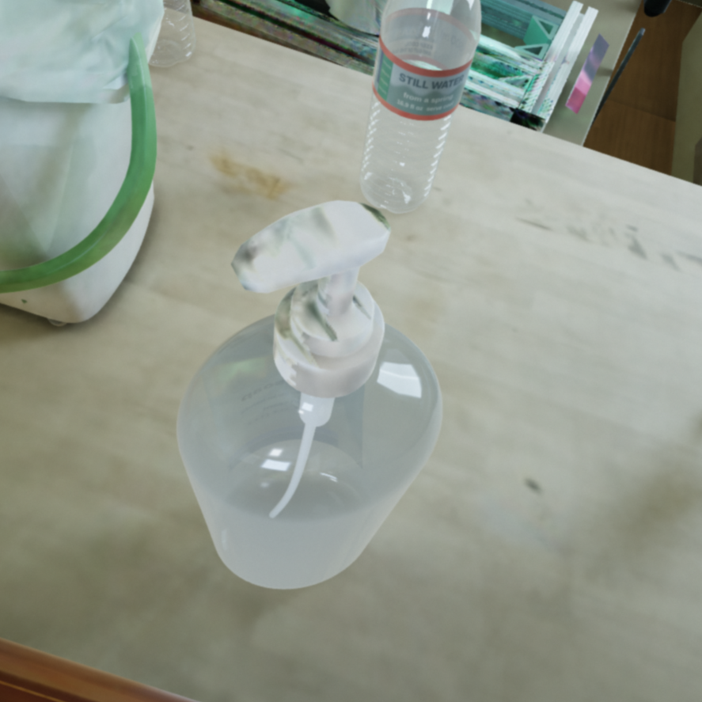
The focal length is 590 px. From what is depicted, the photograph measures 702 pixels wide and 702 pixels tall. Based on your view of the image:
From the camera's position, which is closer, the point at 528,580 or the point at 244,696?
the point at 244,696

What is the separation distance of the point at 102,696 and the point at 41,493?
20.9 cm

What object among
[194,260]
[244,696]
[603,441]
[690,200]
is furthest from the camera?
[690,200]

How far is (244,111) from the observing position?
0.518m

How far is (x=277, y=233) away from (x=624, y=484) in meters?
0.349

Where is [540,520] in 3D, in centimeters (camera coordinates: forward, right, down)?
(36.4, 12.0, 10.7)

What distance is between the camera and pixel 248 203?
0.467m

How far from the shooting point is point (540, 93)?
0.732 m

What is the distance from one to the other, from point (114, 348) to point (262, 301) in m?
0.103

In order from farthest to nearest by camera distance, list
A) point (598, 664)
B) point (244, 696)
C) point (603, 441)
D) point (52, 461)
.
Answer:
point (603, 441)
point (52, 461)
point (598, 664)
point (244, 696)

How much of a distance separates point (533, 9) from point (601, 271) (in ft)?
1.693

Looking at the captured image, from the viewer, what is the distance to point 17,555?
0.323 m

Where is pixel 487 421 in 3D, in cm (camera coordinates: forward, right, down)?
(39.5, 9.3, 4.8)

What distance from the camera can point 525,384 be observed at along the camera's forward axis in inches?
16.25

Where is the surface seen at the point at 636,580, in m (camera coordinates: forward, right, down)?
(0.352, 0.176, 0.141)

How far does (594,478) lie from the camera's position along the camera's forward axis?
382mm

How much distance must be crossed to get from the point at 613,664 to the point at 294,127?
1.519 feet

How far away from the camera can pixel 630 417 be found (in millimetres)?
409

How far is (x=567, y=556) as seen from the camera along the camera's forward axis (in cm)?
35.4

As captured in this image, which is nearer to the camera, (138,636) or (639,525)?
(138,636)

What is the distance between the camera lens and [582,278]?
468 mm

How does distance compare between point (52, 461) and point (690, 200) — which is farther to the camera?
point (690, 200)

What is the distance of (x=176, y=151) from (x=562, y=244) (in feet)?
1.064
